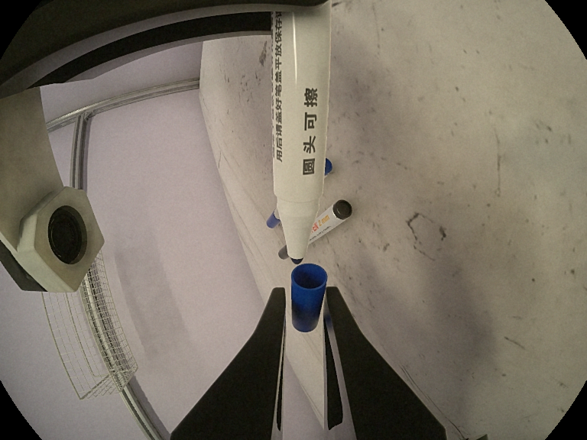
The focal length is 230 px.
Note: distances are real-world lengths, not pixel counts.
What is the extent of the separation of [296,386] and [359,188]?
1.713 feet

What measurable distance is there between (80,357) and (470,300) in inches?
25.76

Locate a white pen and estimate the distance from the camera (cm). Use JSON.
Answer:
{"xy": [334, 220], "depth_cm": 14.6}

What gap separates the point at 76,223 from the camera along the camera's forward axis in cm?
6.1

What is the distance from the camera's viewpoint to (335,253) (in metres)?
0.179

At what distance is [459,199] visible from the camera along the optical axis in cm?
7.9

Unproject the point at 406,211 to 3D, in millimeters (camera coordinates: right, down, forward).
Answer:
(57, -4, 108)

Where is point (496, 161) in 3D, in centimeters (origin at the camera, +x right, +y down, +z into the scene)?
(7.5, -2.2, 6.0)

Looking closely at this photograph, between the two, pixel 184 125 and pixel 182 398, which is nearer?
pixel 182 398

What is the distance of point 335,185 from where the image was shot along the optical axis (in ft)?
0.507

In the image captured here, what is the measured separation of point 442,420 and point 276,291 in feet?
0.545

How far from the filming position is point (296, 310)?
0.294ft

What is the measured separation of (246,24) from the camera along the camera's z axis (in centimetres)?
4.1

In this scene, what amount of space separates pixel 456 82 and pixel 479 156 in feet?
0.099

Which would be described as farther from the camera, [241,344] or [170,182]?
[170,182]

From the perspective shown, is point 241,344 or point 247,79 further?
point 241,344

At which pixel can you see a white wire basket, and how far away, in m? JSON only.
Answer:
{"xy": [135, 368], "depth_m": 0.314}

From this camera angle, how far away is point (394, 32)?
0.246ft

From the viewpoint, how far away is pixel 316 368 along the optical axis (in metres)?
0.307
